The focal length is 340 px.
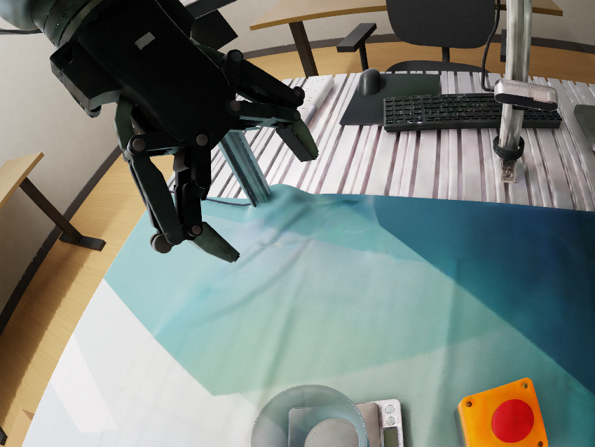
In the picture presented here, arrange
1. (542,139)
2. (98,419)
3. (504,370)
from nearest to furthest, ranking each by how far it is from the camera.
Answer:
1. (504,370)
2. (98,419)
3. (542,139)

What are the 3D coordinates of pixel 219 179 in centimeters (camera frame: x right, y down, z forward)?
(-16.2, -9.2, 70.2)

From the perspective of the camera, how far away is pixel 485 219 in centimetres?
45.7

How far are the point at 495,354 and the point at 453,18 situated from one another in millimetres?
1309

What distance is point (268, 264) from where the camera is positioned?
0.521m

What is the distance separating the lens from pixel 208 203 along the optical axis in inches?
25.95

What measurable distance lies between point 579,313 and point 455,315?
0.568 ft

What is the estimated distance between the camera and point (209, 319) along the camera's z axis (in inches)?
19.03

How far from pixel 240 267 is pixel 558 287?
0.468m

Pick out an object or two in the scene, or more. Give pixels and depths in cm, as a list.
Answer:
- black keyboard (471, 114): 58.7 cm
- clear container (334, 441): 30.9 cm
- orange box (514, 425): 21.5 cm
- mouse (368, 79): 74.6 cm

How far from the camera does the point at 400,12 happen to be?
1217mm

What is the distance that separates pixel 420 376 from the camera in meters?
0.352

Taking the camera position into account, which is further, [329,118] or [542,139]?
[329,118]

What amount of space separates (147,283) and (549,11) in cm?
170.8

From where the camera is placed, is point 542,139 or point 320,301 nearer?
point 320,301

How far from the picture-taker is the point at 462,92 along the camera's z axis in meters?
0.675

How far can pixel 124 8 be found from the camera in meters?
0.162

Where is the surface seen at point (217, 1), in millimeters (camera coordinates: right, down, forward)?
(-81, -226, 294)
